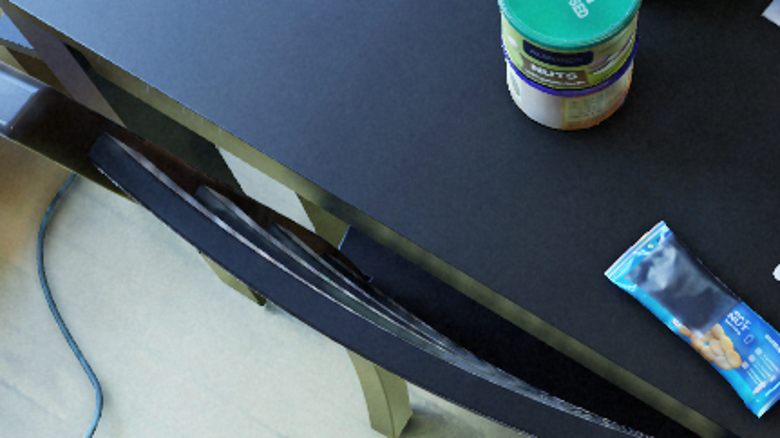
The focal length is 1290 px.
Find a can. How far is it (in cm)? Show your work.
Pixel: (543, 114)
Edge pixels: (512, 96), (627, 96)
Size in the image = 627 − 512 = 115 px
Real size ≈ 7.7 cm
Distance = focal length × real size / size in the image = 1290 × 7.7 / 115 = 86.4 cm
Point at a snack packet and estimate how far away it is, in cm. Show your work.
Pixel: (708, 312)
Edge pixels: (687, 343), (734, 293)
Size in the image = √((734 − 687)² + (343 − 293)²) = 69 px
Real size ≈ 4.4 cm
Distance = focal length × real size / size in the image = 1290 × 4.4 / 69 = 82.3 cm
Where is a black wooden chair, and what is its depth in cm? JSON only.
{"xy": [610, 429], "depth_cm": 56.9}
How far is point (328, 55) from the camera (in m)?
0.900
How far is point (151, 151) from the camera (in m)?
0.688
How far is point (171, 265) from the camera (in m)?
1.653
